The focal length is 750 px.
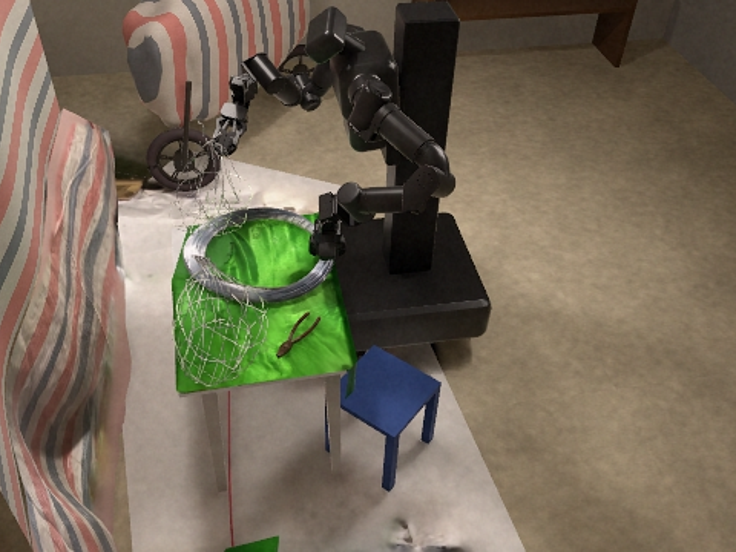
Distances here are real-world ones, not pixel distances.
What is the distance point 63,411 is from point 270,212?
90.1 centimetres

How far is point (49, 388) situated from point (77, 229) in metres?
0.65

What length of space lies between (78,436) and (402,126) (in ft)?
4.20

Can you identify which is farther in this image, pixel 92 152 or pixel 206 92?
pixel 206 92

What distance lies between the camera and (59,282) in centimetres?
199.8

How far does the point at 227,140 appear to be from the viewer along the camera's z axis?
2.31m

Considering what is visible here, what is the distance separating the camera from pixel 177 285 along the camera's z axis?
2264 millimetres

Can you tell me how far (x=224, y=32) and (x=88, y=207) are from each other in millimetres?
1116

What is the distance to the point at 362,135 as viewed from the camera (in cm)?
209.3

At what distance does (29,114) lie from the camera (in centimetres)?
214.4

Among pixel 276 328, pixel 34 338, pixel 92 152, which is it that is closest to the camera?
pixel 34 338

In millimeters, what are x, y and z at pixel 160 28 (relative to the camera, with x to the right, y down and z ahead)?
(-847, -1009, 3034)

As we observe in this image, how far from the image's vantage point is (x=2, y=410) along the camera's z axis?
58.82 inches

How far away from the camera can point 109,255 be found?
2784mm

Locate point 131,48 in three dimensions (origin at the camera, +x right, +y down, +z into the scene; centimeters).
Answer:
(-99.7, -95.8, 313.0)

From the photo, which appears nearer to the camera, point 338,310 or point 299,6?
point 338,310

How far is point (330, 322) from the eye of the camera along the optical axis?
217.0 cm

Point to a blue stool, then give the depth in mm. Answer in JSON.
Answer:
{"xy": [388, 382], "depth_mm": 2340}
